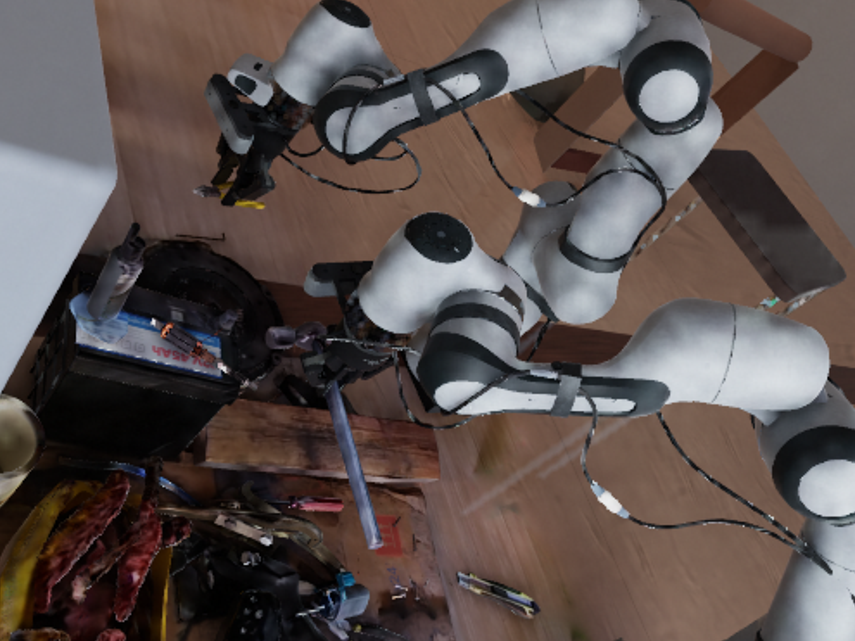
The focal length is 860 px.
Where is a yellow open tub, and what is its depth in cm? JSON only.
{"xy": [7, 598], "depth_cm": 81.9}
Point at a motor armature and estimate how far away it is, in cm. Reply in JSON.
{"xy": [168, 336], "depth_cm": 97.4}
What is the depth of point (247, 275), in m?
1.352
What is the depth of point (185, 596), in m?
1.025
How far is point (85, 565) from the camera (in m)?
0.892
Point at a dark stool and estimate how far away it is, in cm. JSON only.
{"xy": [726, 178], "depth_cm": 162.0}
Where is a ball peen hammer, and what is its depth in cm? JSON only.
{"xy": [373, 538], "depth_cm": 108.0}
